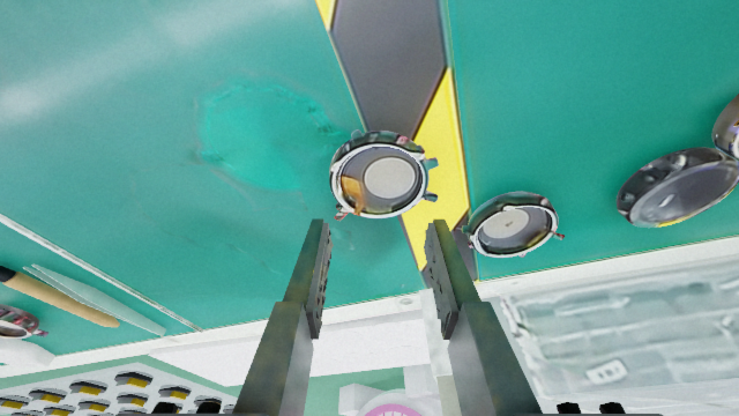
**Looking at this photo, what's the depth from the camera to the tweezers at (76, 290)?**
I'd estimate 0.202 meters.

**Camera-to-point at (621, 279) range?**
I'd estimate 0.213 meters.

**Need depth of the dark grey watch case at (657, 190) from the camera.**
About 0.140 meters.

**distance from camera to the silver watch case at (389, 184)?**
It's about 0.143 meters away.

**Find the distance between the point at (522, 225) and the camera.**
Close to 0.167 meters.

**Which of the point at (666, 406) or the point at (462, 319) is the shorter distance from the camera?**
The point at (462, 319) is the nearer one.

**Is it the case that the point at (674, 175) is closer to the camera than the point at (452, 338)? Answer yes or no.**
No.

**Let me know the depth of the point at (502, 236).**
Maybe 0.173 meters.

